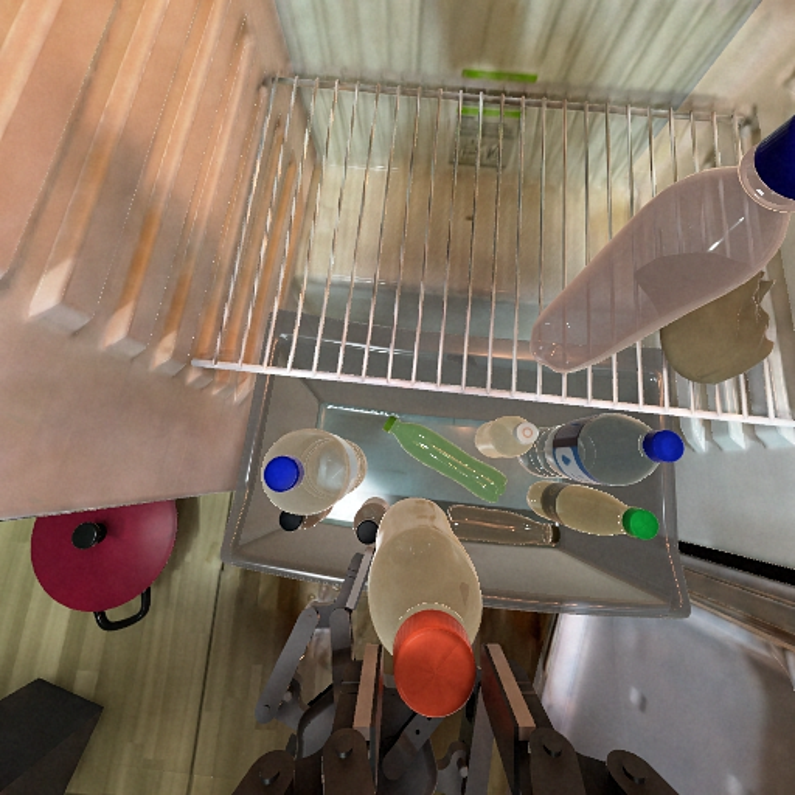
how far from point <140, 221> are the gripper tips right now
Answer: 310 millimetres
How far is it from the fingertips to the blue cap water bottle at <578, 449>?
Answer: 329 millimetres
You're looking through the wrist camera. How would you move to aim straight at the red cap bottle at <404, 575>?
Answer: left 10 millimetres, up 19 millimetres
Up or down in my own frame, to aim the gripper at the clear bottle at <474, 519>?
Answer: down
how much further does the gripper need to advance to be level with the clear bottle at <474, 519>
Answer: 415 millimetres
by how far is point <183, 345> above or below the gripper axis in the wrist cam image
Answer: up 154 millimetres
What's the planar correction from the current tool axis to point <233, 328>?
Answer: left 186 millimetres, up 186 millimetres
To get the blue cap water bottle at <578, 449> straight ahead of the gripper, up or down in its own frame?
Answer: up
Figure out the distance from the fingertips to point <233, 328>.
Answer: 342 millimetres
